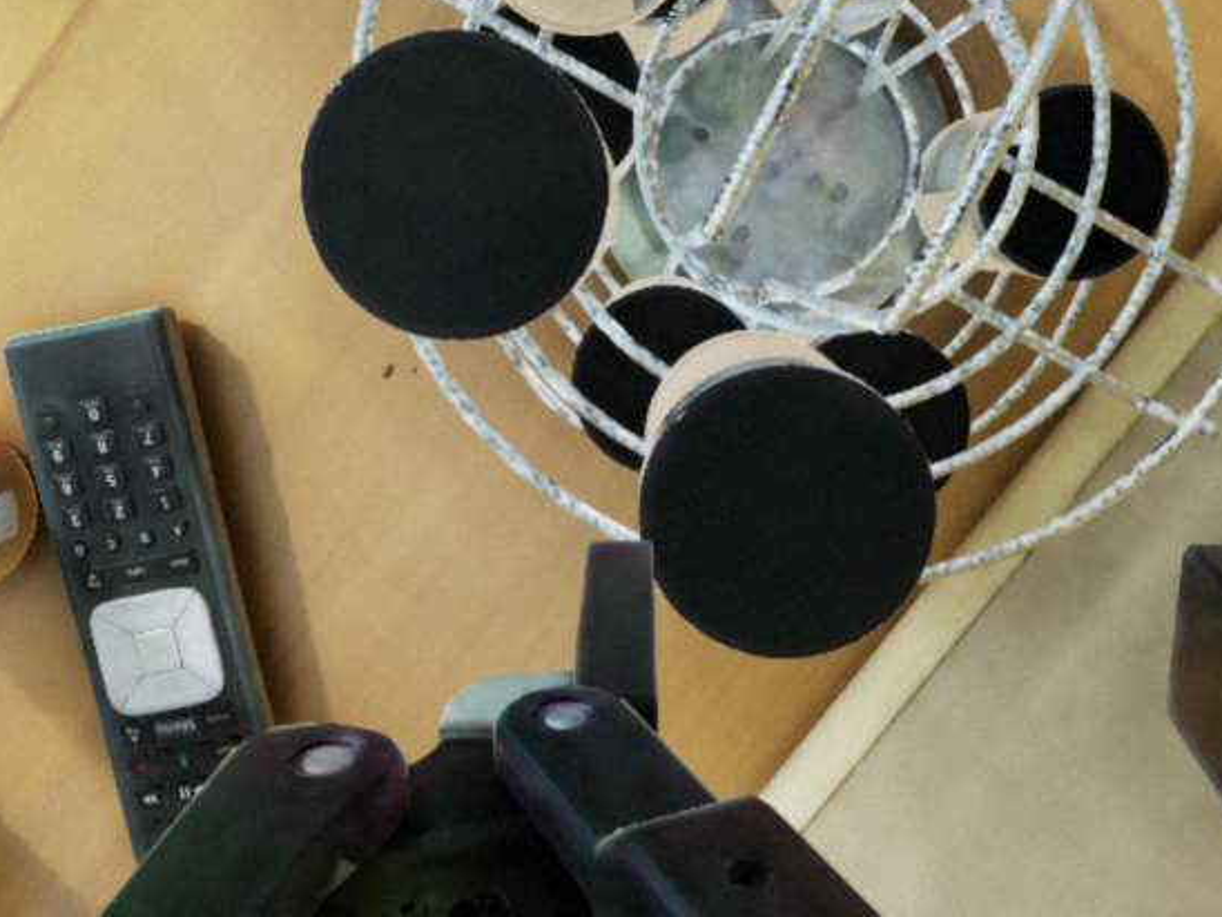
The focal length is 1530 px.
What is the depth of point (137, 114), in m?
0.45
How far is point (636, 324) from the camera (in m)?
0.35
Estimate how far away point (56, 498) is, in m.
0.44
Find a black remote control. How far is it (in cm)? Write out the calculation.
Location: (159, 545)
Edges: (69, 602), (233, 563)
Size in the image = √((233 − 69)² + (602 − 563)²) = 169 px
True size ≈ 4.7 cm
Distance from the camera = focal length × true size / size in the image = 1530 × 4.7 / 169 = 42.6 cm
